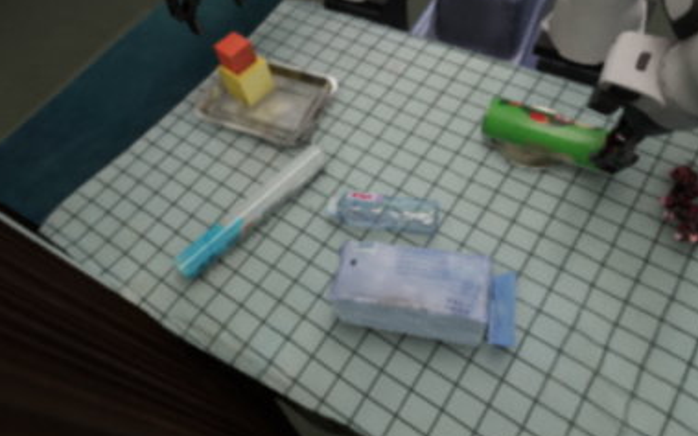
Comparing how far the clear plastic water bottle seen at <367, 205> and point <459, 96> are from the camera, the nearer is the clear plastic water bottle seen at <367, 205>.
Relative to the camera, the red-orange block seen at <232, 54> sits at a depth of 35.5 inches.
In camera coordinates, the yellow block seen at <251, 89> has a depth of 38.0 inches.
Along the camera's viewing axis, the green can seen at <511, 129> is 31.7 inches out.
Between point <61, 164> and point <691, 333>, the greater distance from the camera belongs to point <61, 164>.
